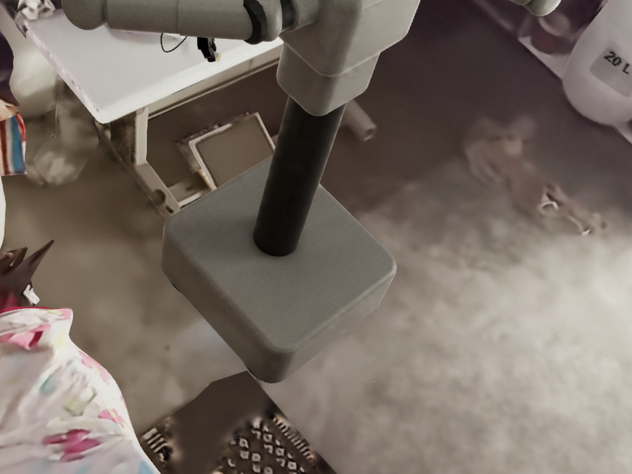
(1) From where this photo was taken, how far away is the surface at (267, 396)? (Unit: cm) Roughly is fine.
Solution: 241 cm
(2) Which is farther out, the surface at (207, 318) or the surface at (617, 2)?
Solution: the surface at (617, 2)
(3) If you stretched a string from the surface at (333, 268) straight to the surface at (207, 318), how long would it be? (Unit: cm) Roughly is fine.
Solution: 38 cm
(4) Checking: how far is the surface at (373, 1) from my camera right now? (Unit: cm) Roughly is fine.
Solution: 157 cm
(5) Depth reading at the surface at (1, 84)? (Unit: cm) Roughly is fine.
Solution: 206 cm
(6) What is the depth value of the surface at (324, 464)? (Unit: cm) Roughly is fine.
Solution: 233 cm
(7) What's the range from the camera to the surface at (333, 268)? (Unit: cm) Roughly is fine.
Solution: 238 cm
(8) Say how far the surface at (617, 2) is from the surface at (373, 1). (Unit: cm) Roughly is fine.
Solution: 170 cm
